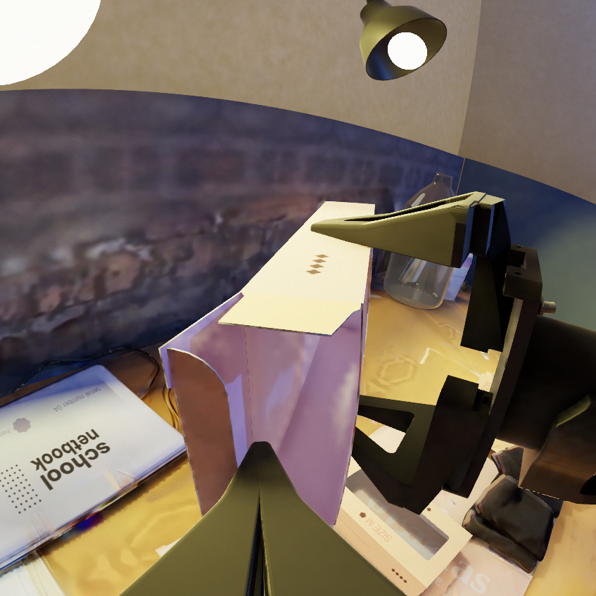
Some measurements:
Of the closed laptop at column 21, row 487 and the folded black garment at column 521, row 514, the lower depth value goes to the closed laptop.
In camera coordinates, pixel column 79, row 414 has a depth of 0.422m.
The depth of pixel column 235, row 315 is 0.089m.
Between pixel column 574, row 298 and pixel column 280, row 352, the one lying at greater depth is pixel column 574, row 298.
